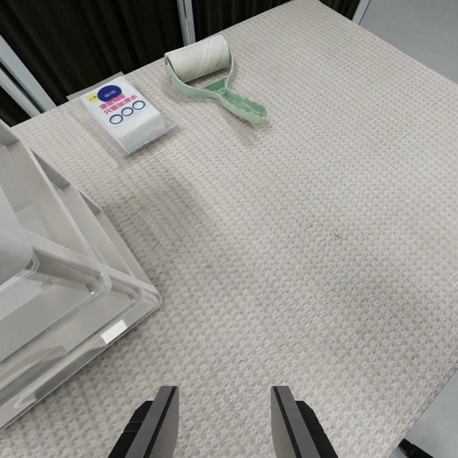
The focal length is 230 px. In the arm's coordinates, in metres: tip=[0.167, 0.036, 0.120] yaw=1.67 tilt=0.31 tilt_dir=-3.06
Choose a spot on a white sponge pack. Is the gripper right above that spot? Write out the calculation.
White sponge pack: pixel (107, 98)
Where the gripper would land: (226, 356)
Gap right in the picture ≈ -0.174 m
Gap up in the picture ≈ 0.333 m
Picture right, in the arm's axes = (cos(yaw), sin(yaw)) = (cos(1.67), sin(1.67)) = (-0.099, 0.995)
Picture up, in the arm's axes = (-sin(yaw), cos(yaw)) = (-0.995, -0.099)
Move = gap right * picture right + gap up * picture up = -0.174 * (-0.099, 0.995) + 0.333 * (-0.995, -0.099) = (-0.314, -0.206) m
Target = tip + move = (0.167, 0.036) + (-0.314, -0.206) = (-0.147, -0.170) m
Distance to move = sqrt((-0.314)^2 + (-0.206)^2) = 0.376 m
Lined up (within 0.02 m)? 0.376 >= 0.02, so no
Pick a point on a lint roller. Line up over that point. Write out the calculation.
Lint roller: pixel (178, 61)
Where the gripper would land: (226, 356)
Gap right in the picture ≈ -0.077 m
Gap up in the picture ≈ 0.406 m
Picture right, in the arm's axes = (cos(yaw), sin(yaw)) = (cos(1.67), sin(1.67)) = (-0.099, 0.995)
Picture up, in the arm's axes = (-sin(yaw), cos(yaw)) = (-0.995, -0.099)
Move = gap right * picture right + gap up * picture up = -0.077 * (-0.099, 0.995) + 0.406 * (-0.995, -0.099) = (-0.396, -0.117) m
Target = tip + move = (0.167, 0.036) + (-0.396, -0.117) = (-0.229, -0.081) m
Distance to move = sqrt((-0.396)^2 + (-0.117)^2) = 0.413 m
Lined up before moving (within 0.02 m)? 0.413 >= 0.02, so no
